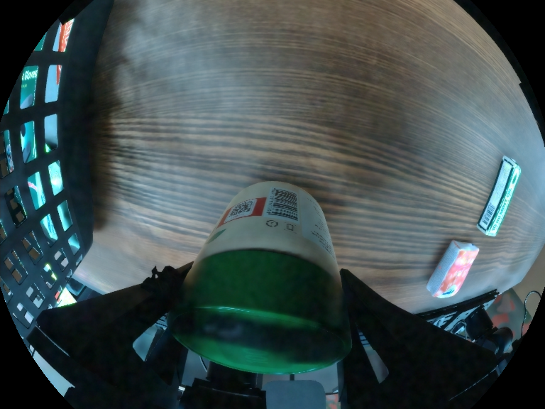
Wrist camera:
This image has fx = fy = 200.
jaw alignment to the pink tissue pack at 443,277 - right by 0.202 m, down by 0.069 m
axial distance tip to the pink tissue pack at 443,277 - 0.052 m
